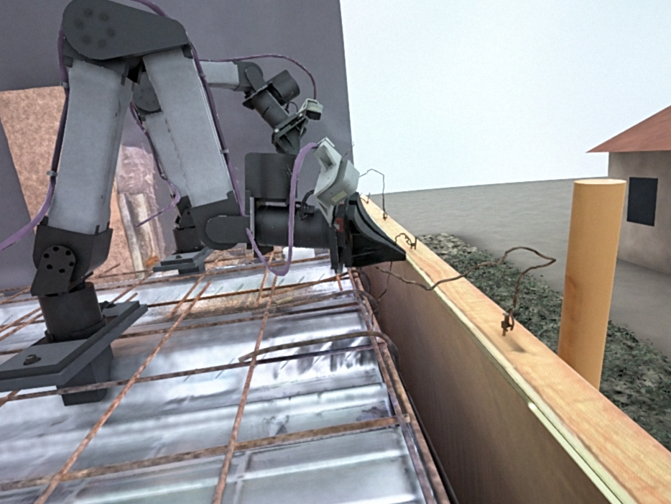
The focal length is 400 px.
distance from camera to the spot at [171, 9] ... 1.12 m
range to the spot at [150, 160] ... 1.20 m
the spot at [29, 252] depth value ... 1.22 m
